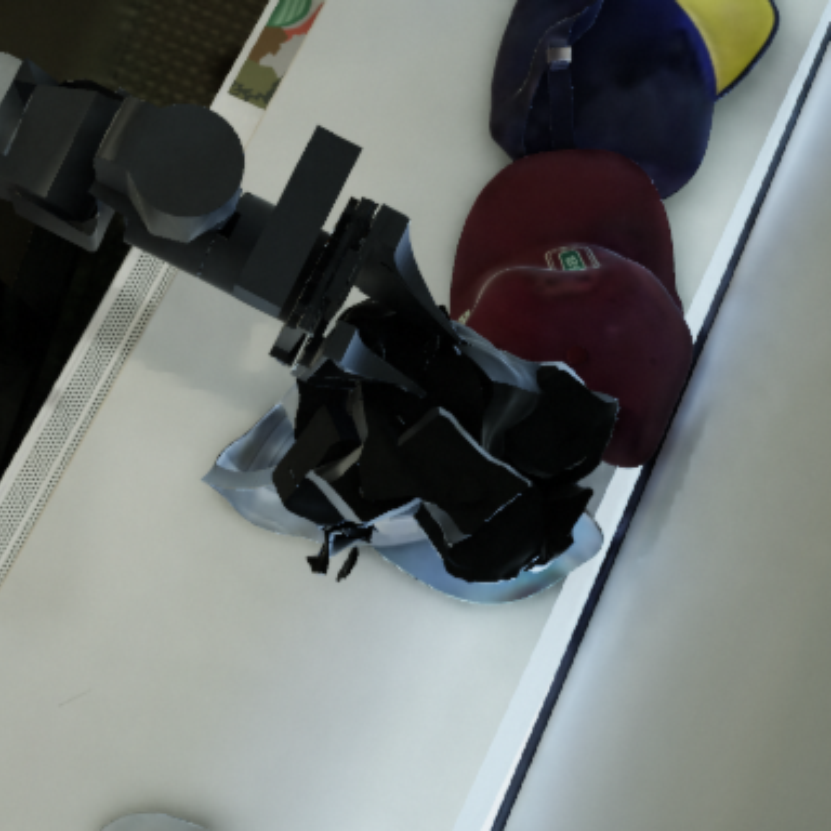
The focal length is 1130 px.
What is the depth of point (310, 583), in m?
0.87
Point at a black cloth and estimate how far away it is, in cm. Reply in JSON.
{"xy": [535, 449], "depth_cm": 72.6}
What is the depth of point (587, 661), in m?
0.73
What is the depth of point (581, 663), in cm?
75.6
